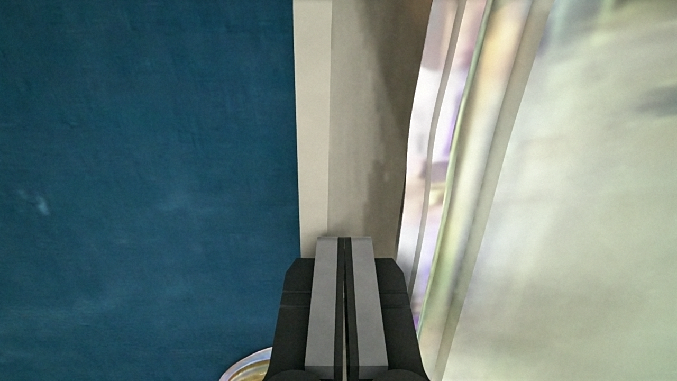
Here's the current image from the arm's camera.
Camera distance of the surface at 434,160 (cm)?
Roughly 7.9cm
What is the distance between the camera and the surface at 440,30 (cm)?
Roughly 6.8cm
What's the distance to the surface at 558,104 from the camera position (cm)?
Roughly 7.0cm
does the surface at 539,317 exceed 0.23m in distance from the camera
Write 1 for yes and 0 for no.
0
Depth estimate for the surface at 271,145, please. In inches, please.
Roughly 5.4in
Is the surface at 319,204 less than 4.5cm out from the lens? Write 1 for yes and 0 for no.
0
